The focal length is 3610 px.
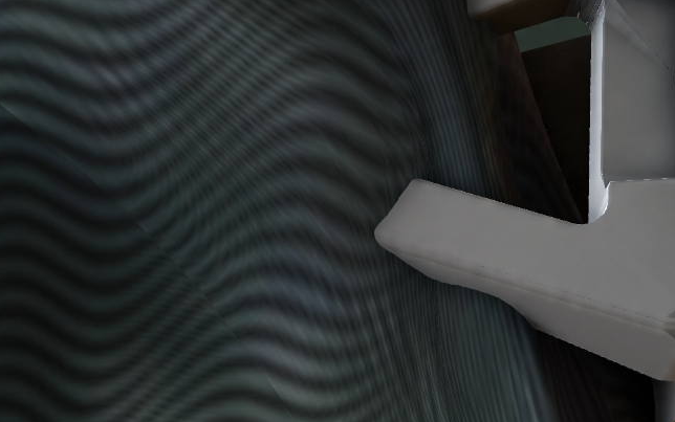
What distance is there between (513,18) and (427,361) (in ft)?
0.16

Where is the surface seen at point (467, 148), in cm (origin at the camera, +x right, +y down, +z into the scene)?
(1.7, -0.8, 47.7)

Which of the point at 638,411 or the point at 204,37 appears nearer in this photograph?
the point at 204,37

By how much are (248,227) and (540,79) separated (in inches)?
3.09

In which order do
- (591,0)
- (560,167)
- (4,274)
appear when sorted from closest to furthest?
1. (4,274)
2. (591,0)
3. (560,167)

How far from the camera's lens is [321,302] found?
1.558ft

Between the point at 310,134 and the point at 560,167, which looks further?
the point at 560,167

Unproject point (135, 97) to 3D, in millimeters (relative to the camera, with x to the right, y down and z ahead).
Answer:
(-26, -15, 469)

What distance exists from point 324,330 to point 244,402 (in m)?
0.01

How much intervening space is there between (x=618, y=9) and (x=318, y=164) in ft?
0.15

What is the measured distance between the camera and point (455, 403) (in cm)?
48.2

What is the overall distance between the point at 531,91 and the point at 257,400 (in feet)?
0.22

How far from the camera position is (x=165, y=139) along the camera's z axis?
0.47 m

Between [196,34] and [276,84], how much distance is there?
0.48 inches

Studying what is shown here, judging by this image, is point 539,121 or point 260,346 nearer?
point 260,346

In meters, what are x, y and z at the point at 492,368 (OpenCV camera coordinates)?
(0.020, 0.021, 0.477)

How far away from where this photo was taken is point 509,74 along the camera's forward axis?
503 mm

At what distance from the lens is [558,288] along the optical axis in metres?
0.47

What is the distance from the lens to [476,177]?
0.48 metres

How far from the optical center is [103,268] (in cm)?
46.6

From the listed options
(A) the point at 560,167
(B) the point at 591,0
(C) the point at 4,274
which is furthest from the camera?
(A) the point at 560,167

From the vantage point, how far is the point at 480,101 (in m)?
0.48

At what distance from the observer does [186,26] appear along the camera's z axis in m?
0.47
